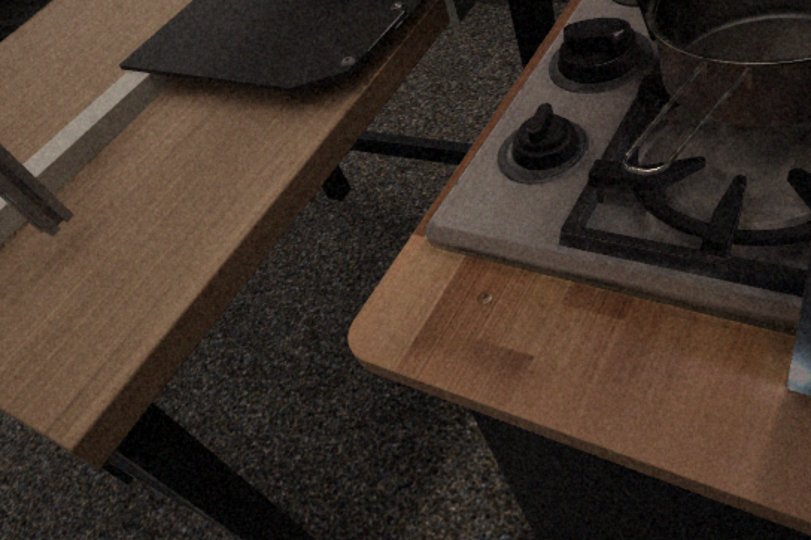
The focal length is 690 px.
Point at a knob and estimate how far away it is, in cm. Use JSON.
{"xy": [586, 51], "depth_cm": 38.9}
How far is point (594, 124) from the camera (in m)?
0.369
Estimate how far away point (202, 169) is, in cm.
48.7
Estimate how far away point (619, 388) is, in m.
0.282
